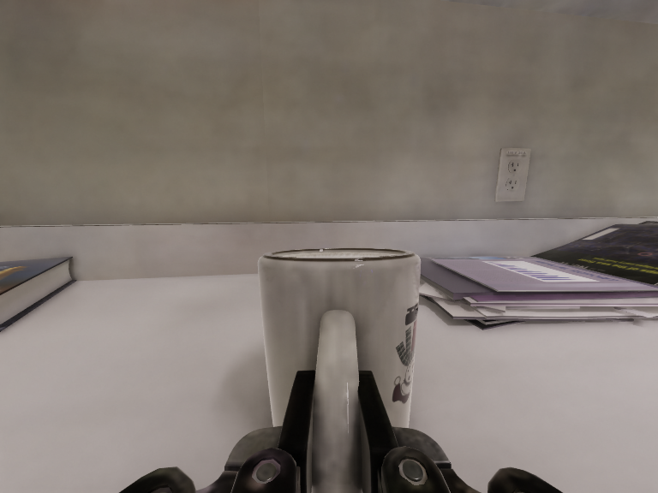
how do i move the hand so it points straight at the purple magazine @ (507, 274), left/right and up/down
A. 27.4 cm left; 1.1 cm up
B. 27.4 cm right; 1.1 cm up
B. 27.4 cm right; 1.1 cm up
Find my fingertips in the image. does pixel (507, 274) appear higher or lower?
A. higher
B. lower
A. higher
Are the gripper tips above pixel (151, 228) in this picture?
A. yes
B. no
B. no
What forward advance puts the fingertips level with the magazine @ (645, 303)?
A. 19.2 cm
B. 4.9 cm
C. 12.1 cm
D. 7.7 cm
A. 19.2 cm
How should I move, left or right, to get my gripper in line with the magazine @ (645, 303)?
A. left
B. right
B. right
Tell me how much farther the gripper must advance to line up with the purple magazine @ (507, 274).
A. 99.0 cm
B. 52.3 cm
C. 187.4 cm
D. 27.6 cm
D. 27.6 cm
